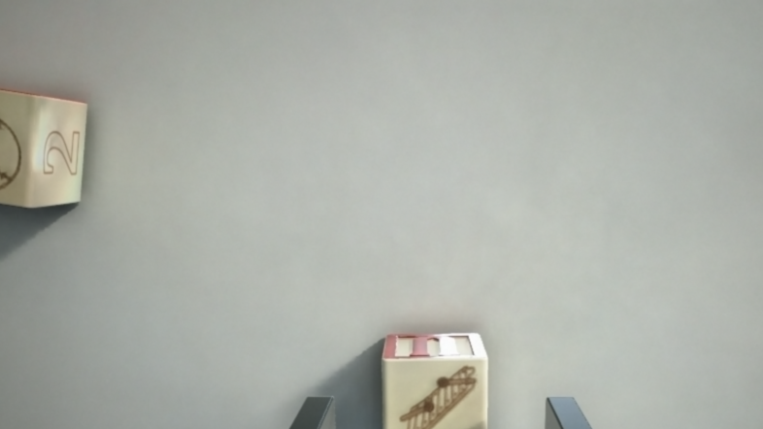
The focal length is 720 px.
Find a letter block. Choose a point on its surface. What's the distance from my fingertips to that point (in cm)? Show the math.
Where the fingertips would meet: at (439, 427), depth ≈ 19.3 cm
Letter block: at (450, 419), depth ≈ 20.5 cm
Forward = object depth - fingertip depth = 20.5 - 19.3 = 1.2 cm
Right of the fingertips ≈ 0.3 cm
Down from the fingertips ≈ 0.0 cm
Total distance = √(forward² + right² + down²) = √(1.2² + 0.3² + 0.0²) = 1.2 cm
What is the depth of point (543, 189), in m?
0.225
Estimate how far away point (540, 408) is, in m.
0.237
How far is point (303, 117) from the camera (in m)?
0.220
